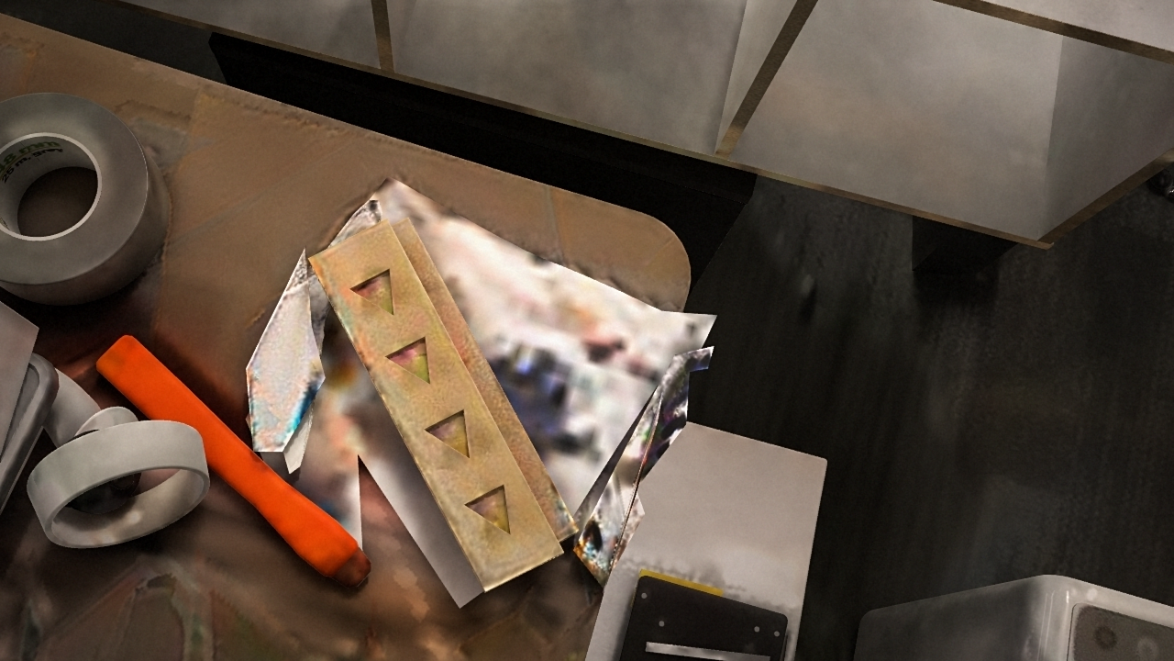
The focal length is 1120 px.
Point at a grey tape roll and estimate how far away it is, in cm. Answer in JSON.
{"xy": [123, 250], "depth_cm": 63.0}
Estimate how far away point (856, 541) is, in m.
1.420
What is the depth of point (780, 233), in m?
1.520
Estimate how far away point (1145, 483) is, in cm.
148.0
